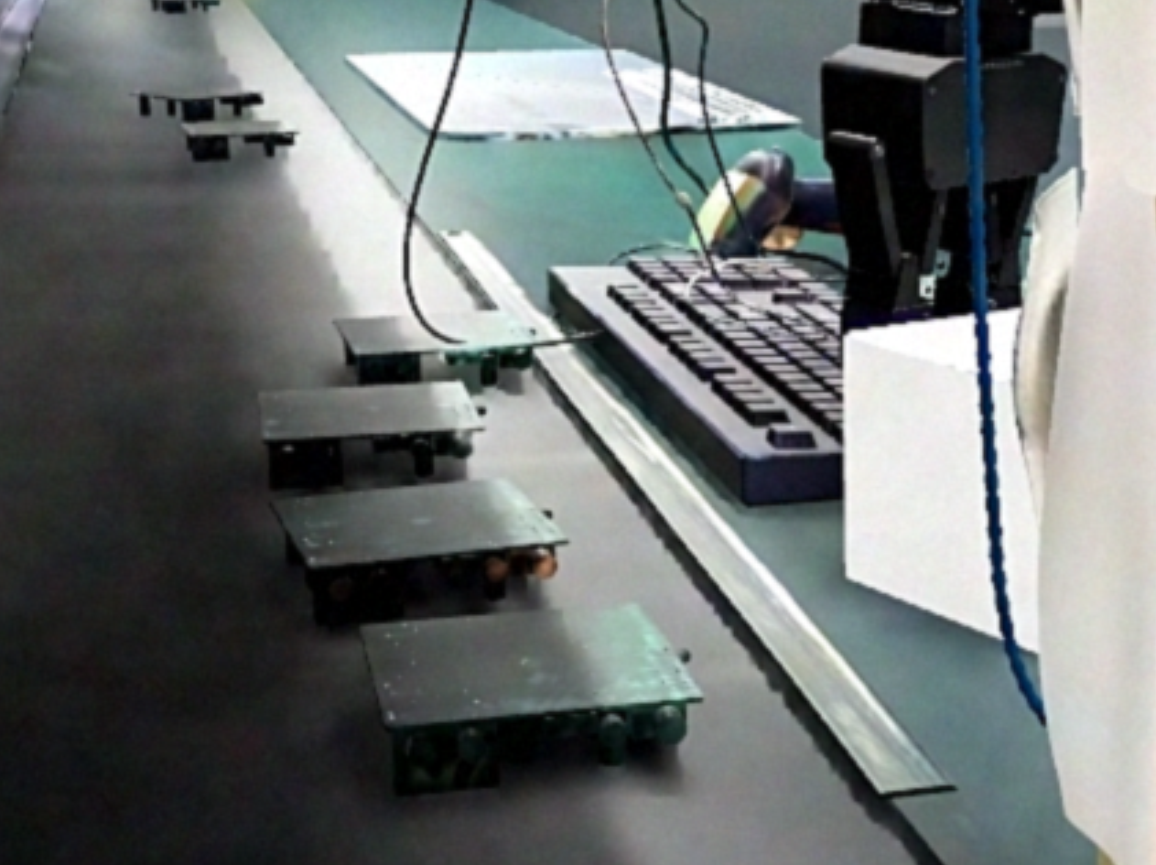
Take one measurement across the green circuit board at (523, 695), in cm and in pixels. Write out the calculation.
Actual size ≈ 9.1 cm
Edge pixels: (379, 711), (693, 678)
Apparent size = √((693 − 379)² + (711 − 678)²) = 316 px
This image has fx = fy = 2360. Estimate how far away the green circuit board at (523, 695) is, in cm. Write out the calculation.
Distance = focal length × actual size / apparent size = 2360 × 9.1 / 316 = 68.0 cm
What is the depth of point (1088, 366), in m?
0.526
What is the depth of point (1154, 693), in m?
0.531
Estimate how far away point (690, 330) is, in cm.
113.4
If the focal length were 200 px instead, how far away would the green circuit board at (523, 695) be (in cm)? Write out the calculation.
Distance = focal length × actual size / apparent size = 200 × 9.1 / 316 = 5.8 cm
